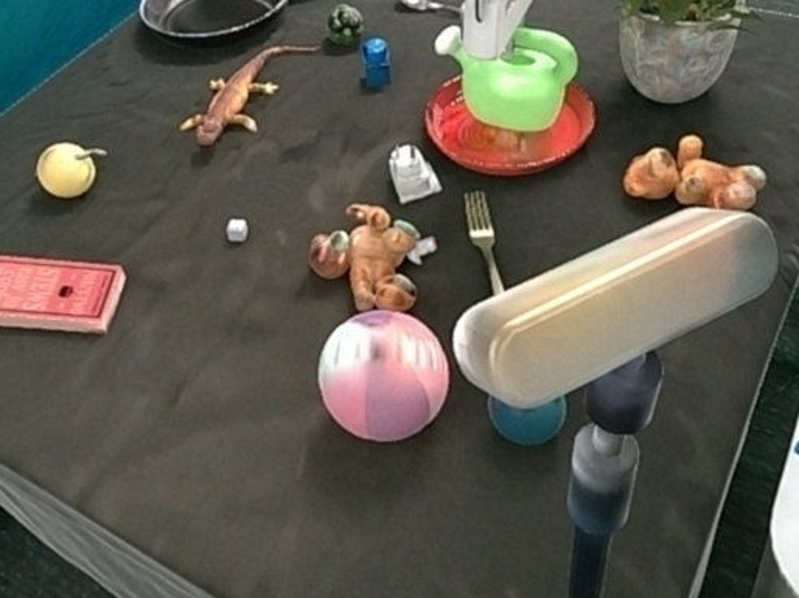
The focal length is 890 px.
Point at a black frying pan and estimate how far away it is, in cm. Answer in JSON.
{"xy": [241, 5], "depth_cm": 139.2}
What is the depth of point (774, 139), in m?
1.005
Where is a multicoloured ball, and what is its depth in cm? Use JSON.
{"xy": [401, 381], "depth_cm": 71.5}
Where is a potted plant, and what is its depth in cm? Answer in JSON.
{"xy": [670, 53], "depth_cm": 100.0}
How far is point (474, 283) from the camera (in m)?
0.900
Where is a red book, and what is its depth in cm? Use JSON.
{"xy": [59, 305], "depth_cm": 92.7}
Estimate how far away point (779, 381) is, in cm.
140.3
